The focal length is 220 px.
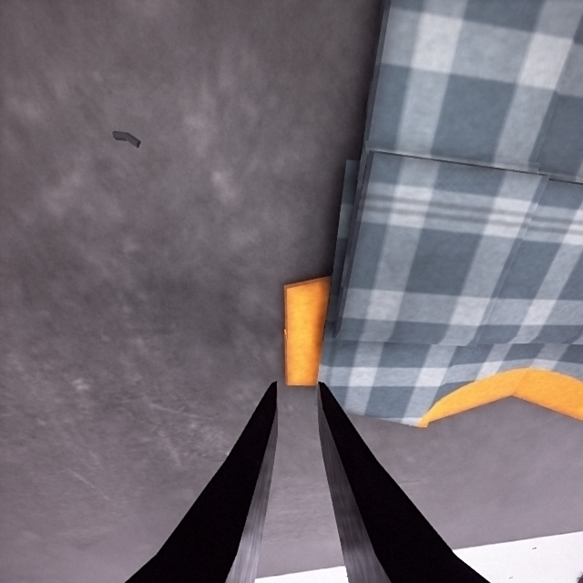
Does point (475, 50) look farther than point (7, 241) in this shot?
No

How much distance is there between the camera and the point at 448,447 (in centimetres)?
17.2

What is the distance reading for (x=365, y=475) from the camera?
6.4 cm

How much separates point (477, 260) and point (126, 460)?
24.4 cm

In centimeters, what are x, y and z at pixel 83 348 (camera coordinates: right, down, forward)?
(-11.3, 3.1, 11.8)

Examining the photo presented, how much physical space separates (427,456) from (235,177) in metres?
0.240

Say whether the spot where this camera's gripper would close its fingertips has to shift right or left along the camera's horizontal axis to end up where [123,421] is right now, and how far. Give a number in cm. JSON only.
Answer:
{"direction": "left", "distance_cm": 11.2}

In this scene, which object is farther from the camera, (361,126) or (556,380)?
(556,380)

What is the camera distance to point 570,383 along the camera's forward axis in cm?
13.9

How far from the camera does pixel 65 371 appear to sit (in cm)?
12.3

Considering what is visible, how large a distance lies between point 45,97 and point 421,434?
273mm

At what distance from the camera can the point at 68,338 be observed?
115 mm

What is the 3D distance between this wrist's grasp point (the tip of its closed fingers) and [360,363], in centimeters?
3.7

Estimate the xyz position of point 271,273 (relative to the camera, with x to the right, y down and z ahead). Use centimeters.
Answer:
(-1.0, -0.9, 10.9)

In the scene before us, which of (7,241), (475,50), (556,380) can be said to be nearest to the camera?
(475,50)

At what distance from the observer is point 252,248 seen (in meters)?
0.103

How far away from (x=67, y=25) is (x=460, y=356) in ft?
0.708

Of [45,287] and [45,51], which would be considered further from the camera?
[45,287]

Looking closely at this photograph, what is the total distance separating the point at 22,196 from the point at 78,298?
47mm

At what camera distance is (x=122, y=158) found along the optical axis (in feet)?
0.284

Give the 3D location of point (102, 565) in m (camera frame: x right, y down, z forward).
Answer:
(-0.181, 0.262, 0.207)

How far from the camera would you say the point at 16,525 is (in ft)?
0.572

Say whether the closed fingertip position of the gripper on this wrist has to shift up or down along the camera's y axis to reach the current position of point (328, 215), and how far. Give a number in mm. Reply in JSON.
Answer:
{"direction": "up", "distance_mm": 85}

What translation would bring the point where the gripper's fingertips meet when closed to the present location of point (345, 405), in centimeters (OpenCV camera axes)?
(2.9, 1.8, 2.3)

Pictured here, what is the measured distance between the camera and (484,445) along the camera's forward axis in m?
0.174

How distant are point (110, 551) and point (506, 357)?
362 millimetres

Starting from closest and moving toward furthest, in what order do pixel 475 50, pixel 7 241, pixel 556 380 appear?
pixel 475 50
pixel 7 241
pixel 556 380
